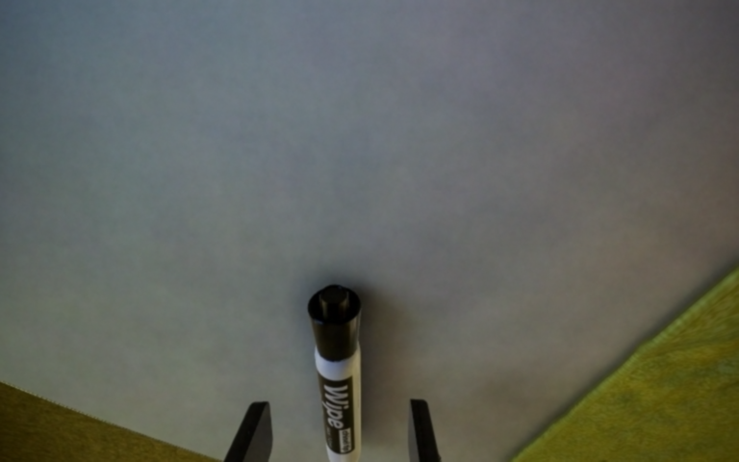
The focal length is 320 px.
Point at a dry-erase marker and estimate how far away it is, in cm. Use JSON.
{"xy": [342, 385], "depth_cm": 13.0}
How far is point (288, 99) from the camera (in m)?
0.090
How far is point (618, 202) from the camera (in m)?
0.107
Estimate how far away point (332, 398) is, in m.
0.136
